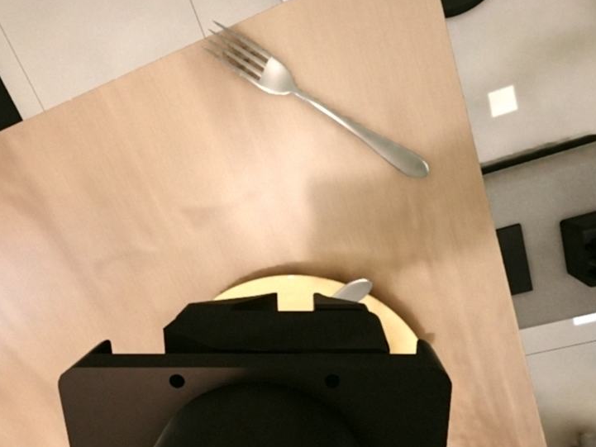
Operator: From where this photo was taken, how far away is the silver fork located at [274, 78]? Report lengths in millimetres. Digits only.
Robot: 220
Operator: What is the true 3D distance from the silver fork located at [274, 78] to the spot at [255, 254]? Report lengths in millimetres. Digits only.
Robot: 138
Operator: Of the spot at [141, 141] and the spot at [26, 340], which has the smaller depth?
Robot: spot at [141, 141]
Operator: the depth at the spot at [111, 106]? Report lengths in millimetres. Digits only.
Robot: 250
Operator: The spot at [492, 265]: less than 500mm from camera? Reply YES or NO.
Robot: YES
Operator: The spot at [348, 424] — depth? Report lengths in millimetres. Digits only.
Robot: 81
